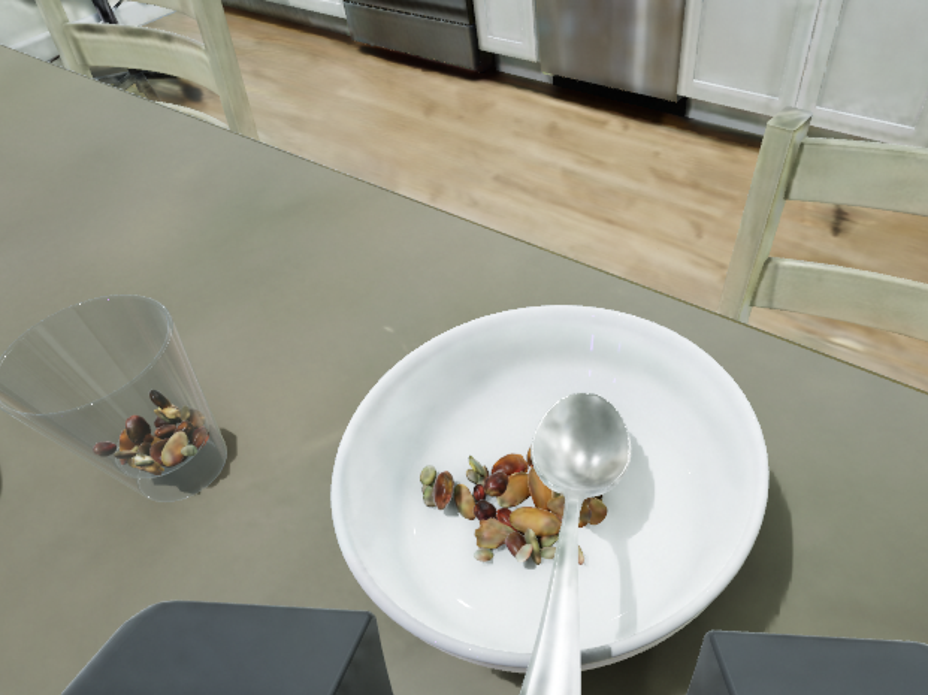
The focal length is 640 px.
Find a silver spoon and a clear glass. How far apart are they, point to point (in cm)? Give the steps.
Silver spoon: pixel (588, 441), depth: about 26.8 cm
Clear glass: pixel (120, 422), depth: about 26.9 cm
Difference across the image: about 19.7 cm
Depth difference = 26.9 - 26.8 = 0.1 cm
Total distance = sqrt(difference across the image^2 + depth difference^2) = sqrt(19.7^2 + 0.1^2) = 19.7 cm
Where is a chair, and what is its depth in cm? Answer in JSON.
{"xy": [891, 304], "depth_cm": 52.8}
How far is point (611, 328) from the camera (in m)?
0.289
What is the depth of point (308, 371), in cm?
38.4
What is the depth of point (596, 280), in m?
0.415
